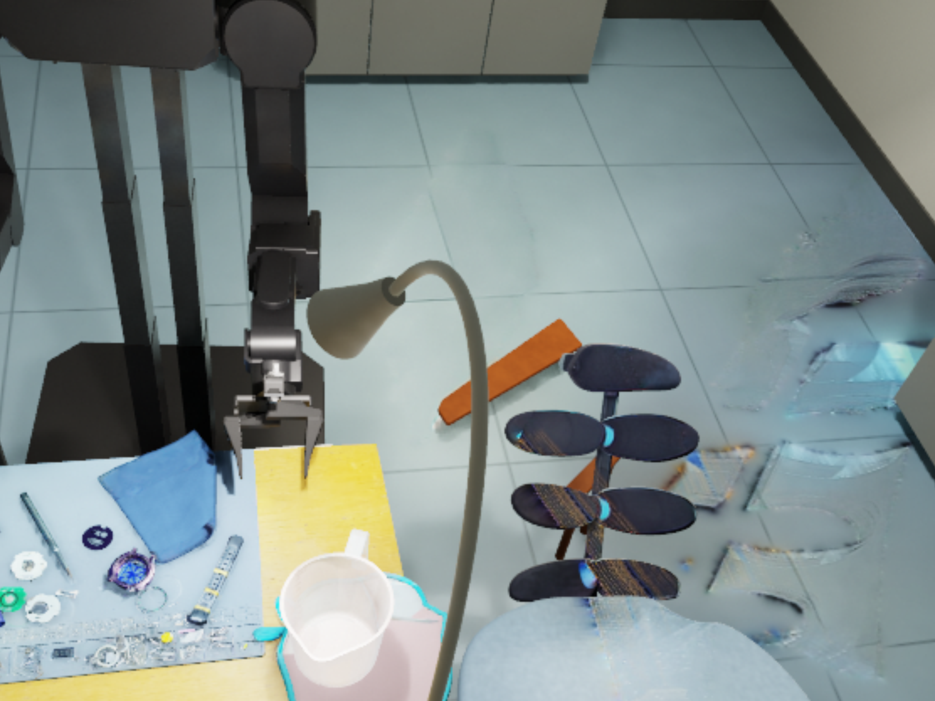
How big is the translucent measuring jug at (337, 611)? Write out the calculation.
Real size ≈ 15.4 cm
Edges: (314, 557), (366, 675)
Apparent size = √((366 − 314)² + (675 − 557)²) = 129 px
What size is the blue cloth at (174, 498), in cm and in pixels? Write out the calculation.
Real size ≈ 12.4 cm
Edges: (129, 521), (216, 477)
Apparent size = √((216 − 129)² + (521 − 477)²) = 97 px
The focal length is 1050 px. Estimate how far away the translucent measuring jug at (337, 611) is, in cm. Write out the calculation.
Depth = focal length × real size / apparent size = 1050 × 15.4 / 129 = 125.3 cm
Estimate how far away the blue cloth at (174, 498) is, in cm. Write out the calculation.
Depth = focal length × real size / apparent size = 1050 × 12.4 / 97 = 134.2 cm
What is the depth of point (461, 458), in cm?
259.6
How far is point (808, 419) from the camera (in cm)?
284.3
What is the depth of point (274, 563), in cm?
134.3
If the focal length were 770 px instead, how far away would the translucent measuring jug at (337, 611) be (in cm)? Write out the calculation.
Depth = focal length × real size / apparent size = 770 × 15.4 / 129 = 91.9 cm
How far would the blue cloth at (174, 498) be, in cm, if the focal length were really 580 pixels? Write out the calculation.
Depth = focal length × real size / apparent size = 580 × 12.4 / 97 = 74.1 cm
